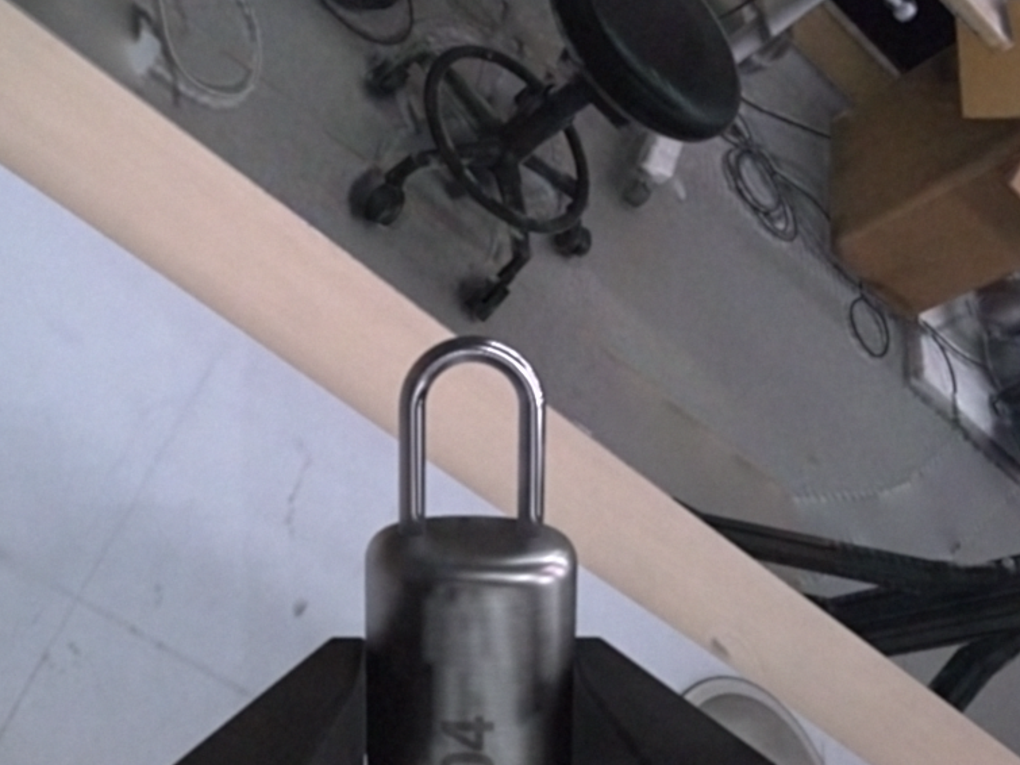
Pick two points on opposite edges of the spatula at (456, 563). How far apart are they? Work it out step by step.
Physical span ~ 2.2 cm
Opposite edges: (364, 563), (577, 563)
Span in the image = 577 - 364 = 213 px
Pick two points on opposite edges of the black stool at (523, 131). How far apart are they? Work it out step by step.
Physical span ~ 54.4 cm
Opposite edges: (380, 224), (711, 12)
Span in the image = sqrt((711 - 380)**2 + (224 - 12)**2) = 393 px
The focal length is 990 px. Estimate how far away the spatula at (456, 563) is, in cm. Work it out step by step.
Distance = focal length * physical span / span in the image = 990 * 2.2 / 213 = 10.2 cm
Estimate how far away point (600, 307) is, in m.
1.67
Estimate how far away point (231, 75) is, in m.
1.39
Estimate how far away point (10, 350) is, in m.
0.37
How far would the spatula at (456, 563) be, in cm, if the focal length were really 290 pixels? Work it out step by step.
Distance = focal length * physical span / span in the image = 290 * 2.2 / 213 = 3.0 cm
